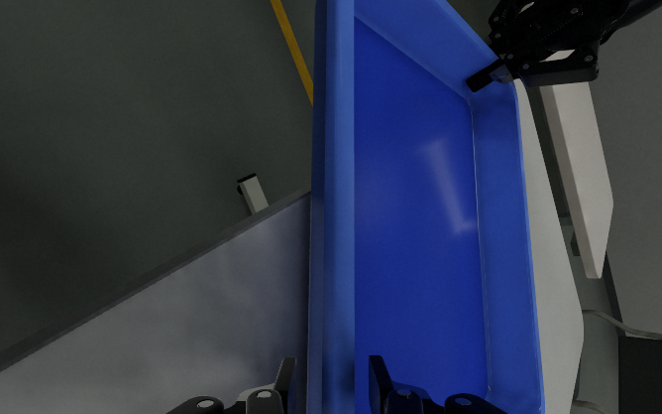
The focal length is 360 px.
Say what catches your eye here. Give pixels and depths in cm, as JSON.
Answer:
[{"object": "chair", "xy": [598, 408], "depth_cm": 158.0}]

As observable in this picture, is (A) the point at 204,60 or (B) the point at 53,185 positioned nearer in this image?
(B) the point at 53,185

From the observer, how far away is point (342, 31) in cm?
18.9

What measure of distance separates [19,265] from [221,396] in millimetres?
763

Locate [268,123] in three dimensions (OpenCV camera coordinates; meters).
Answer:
(-0.204, -0.271, 1.168)

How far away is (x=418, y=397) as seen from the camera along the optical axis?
124 mm

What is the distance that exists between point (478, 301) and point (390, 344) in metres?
0.152

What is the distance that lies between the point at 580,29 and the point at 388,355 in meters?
0.317

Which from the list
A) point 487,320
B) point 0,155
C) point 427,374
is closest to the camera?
point 427,374

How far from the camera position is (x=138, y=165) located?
870 millimetres

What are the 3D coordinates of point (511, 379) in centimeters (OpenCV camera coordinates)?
(17.6, 16.7, 35.5)

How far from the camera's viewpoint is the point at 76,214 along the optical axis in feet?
2.528

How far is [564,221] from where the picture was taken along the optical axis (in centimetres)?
105.1

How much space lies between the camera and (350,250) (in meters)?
0.175

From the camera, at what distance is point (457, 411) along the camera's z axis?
0.115 meters

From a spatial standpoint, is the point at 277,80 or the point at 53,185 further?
the point at 277,80

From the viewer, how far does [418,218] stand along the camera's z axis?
0.304 meters

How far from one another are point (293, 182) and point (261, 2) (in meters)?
0.612
